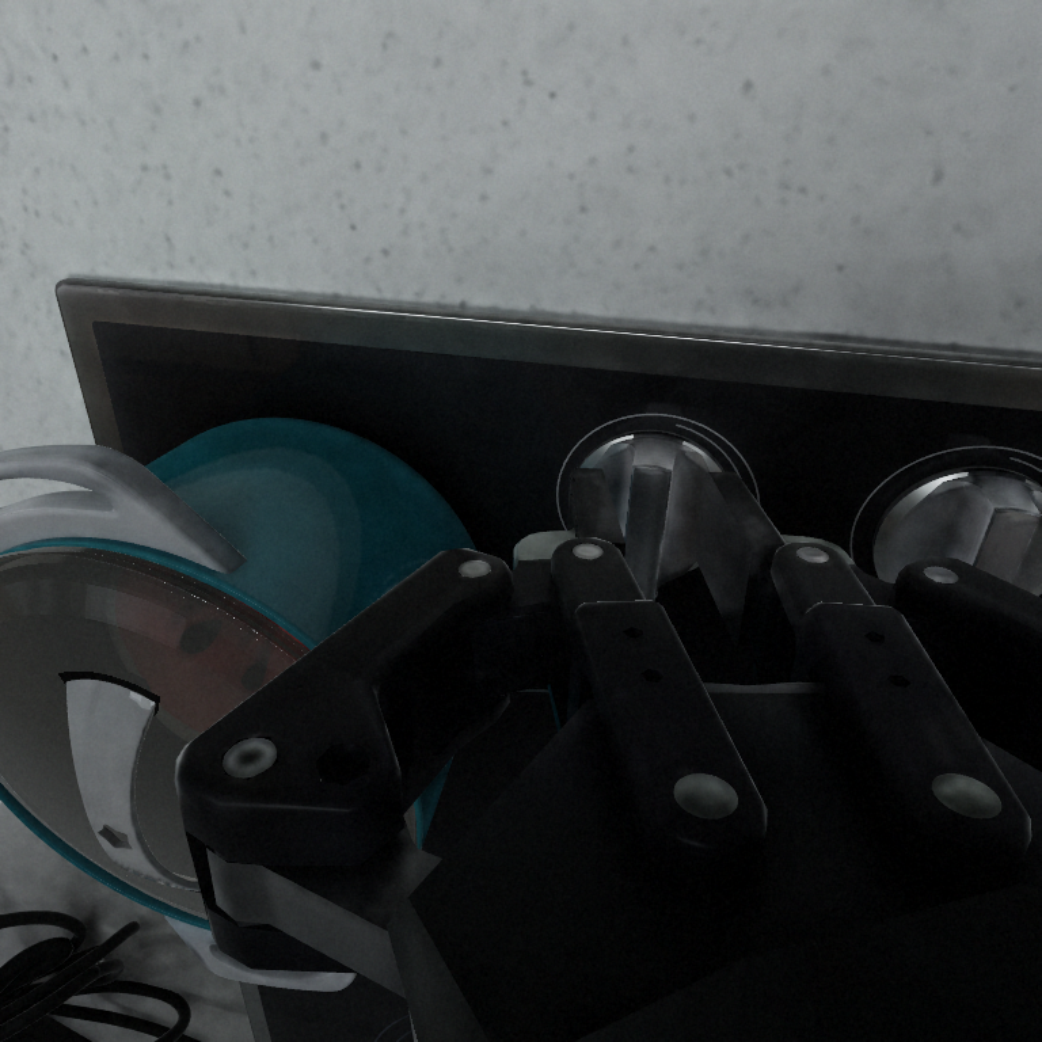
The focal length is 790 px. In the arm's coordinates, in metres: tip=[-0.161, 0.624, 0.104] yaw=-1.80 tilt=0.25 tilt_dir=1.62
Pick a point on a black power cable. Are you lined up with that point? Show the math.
Black power cable: at (121, 1018)
Going straight down, the gripper lands at: (651, 495)
Gap right in the image ~ -0.244 m
Gap up in the image ~ -0.354 m
Image right, in the arm's axes = (cos(yaw), sin(yaw)) = (cos(-1.80), sin(-1.80)) = (-0.227, -0.974)
Image up, in the arm's axes = (-sin(yaw), cos(yaw)) = (0.974, -0.227)
Move = gap right * image right + gap up * image up = -0.244 * (-0.227, -0.974) + (-0.354) * (0.974, -0.227) = (-0.289, 0.318) m
Goal = tip + move = (-0.161, 0.624) + (-0.289, 0.318) = (-0.450, 0.942) m
Length of the move = sqrt((-0.289)**2 + 0.318**2) = 0.430 m
Lined up (within 0.02 m)? 0.430 >= 0.02, so no
